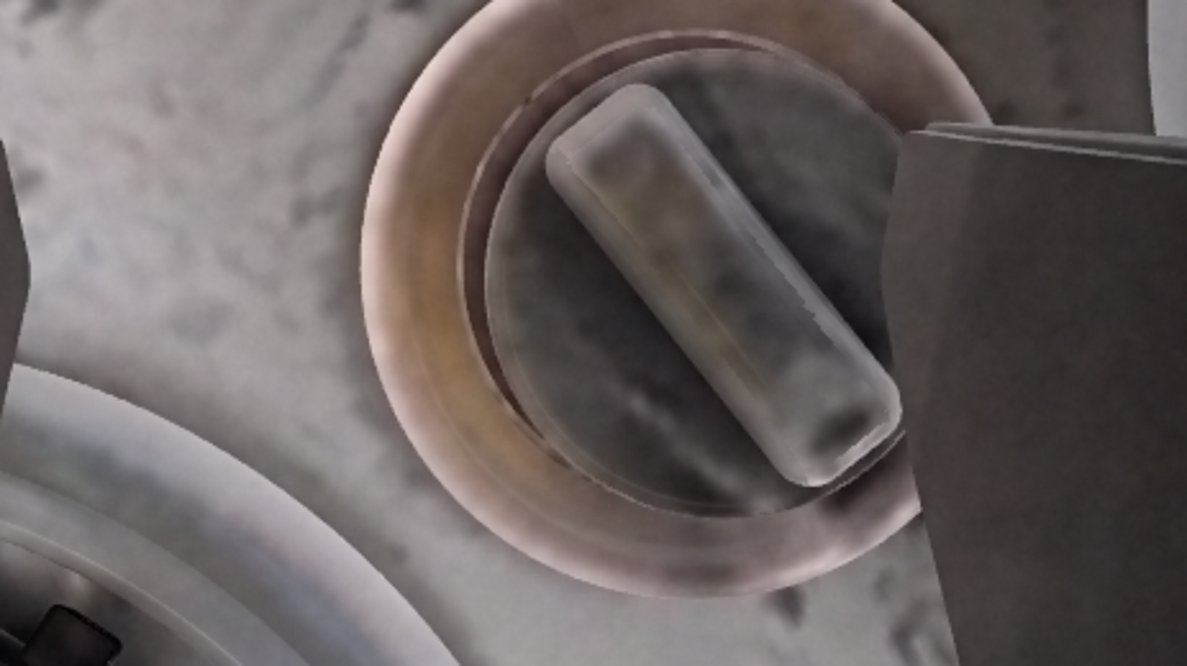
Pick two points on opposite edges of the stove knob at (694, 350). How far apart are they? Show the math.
Real size ~ 3.6 cm
Opposite edges: (691, 51), (696, 517)
Size in pixels = sqrt((696 - 691)**2 + (517 - 51)**2) = 466 px
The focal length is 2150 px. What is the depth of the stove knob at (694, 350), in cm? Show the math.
Distance from the camera = focal length * real size / size in pixels = 2150 * 3.6 / 466 = 16.6 cm
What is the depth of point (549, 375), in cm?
16.6
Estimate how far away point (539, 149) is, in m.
0.167
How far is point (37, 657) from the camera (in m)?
0.161
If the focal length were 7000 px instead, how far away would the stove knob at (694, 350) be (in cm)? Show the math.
Distance from the camera = focal length * real size / size in pixels = 7000 * 3.6 / 466 = 54.1 cm
